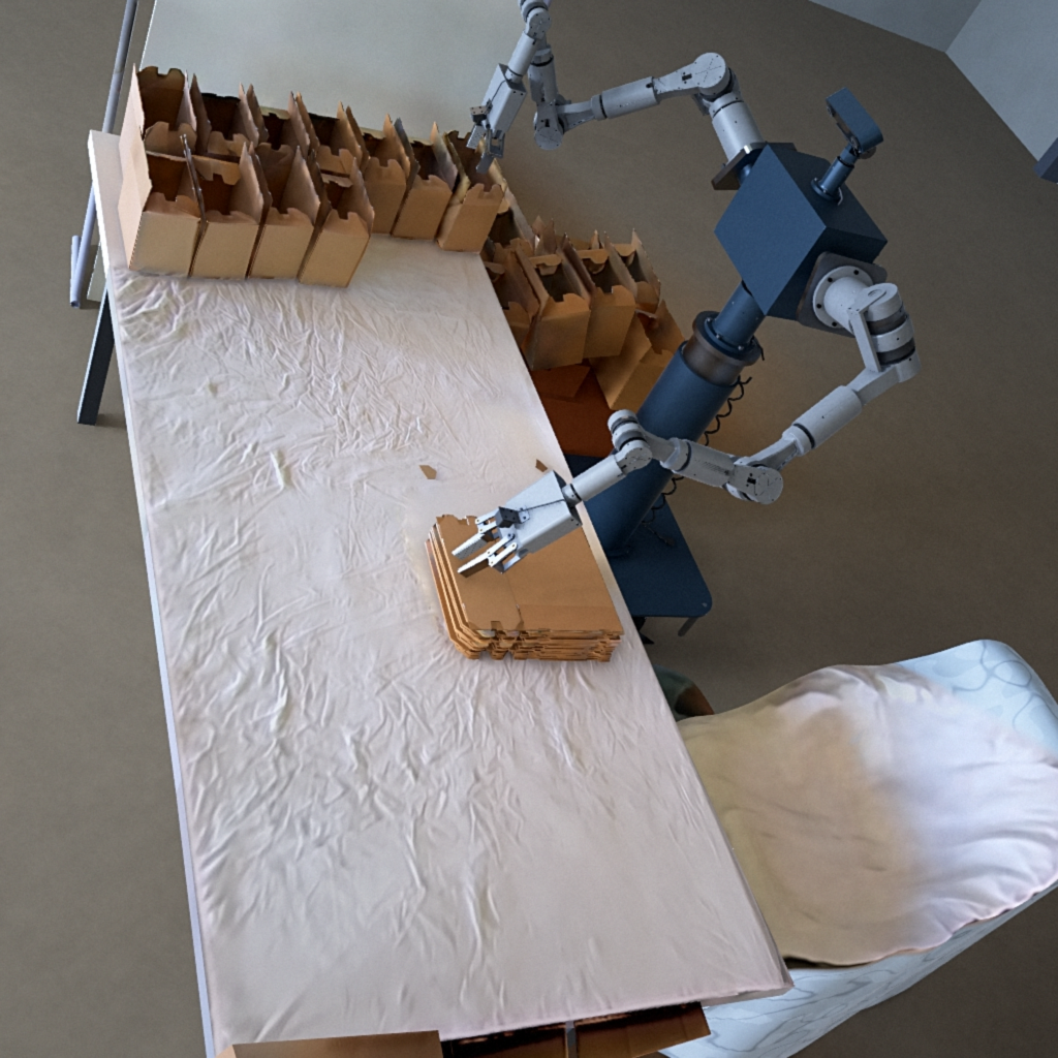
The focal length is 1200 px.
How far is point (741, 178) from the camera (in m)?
2.491
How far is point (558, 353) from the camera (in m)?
2.882
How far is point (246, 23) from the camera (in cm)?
263.3
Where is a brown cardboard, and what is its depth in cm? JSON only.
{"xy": [656, 1035], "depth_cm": 161.9}
